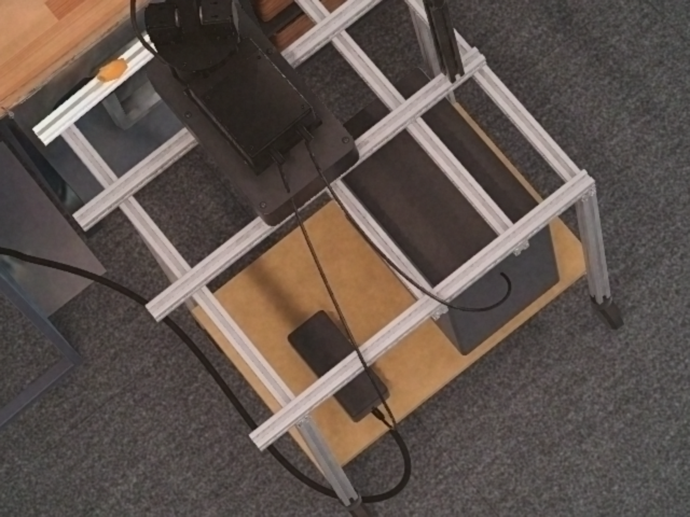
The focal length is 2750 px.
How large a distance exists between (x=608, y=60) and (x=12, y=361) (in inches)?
35.18

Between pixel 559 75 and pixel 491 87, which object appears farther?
pixel 559 75

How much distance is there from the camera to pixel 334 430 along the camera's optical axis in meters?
3.412

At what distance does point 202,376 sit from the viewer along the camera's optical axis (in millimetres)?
3634

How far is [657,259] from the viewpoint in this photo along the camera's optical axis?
3.599m

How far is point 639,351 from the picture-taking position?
356.5cm

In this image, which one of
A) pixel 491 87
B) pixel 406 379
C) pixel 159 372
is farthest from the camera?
pixel 159 372

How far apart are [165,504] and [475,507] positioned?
0.406 metres

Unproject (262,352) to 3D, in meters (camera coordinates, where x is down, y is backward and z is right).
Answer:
(0.118, -3.455, -0.103)

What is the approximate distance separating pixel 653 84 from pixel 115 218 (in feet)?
2.442

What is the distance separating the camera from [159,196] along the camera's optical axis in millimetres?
3719

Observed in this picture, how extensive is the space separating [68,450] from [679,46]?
3.200ft

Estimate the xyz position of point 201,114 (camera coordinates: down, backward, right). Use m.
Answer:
(-0.164, -3.132, -0.164)

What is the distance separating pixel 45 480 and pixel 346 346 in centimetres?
48.6

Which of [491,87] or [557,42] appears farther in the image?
[557,42]

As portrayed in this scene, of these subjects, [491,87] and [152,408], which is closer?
[491,87]

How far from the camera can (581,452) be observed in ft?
11.596

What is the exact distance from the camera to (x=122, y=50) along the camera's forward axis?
333.4 centimetres

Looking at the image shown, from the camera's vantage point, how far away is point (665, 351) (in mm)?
3560

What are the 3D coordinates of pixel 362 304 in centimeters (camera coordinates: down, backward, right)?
(5.8, -345.6, 2.2)

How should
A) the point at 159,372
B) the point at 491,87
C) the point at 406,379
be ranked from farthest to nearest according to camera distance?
the point at 159,372
the point at 406,379
the point at 491,87

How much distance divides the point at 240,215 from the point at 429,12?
775mm

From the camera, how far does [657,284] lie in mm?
3589
